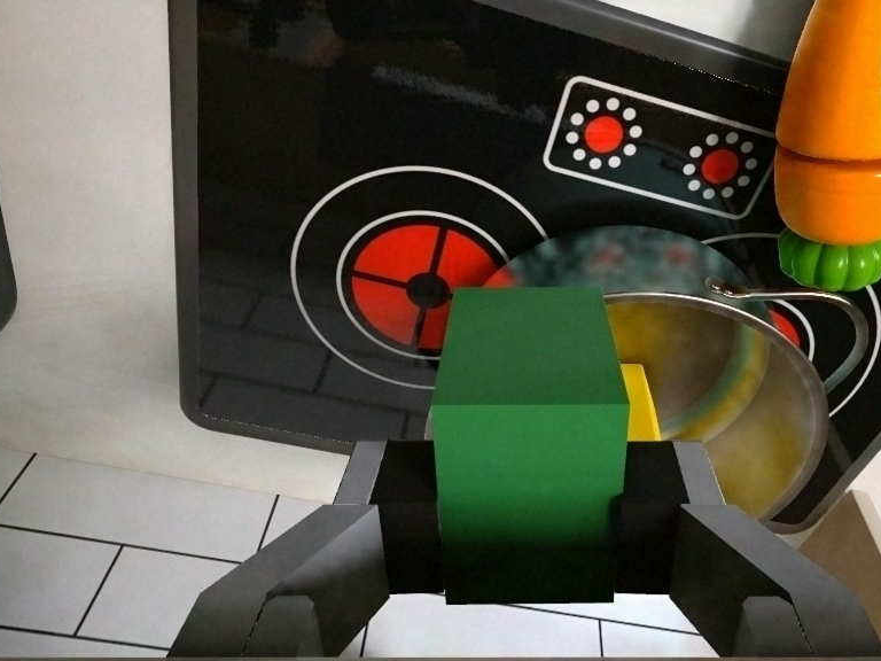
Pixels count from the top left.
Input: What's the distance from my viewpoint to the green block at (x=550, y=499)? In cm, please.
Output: 9.9 cm.
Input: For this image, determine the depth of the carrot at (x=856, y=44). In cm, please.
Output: 16.1 cm.
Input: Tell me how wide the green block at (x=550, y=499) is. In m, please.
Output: 0.026 m.
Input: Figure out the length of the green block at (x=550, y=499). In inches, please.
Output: 2.0 in.
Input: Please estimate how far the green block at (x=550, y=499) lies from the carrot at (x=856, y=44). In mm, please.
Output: 130 mm.
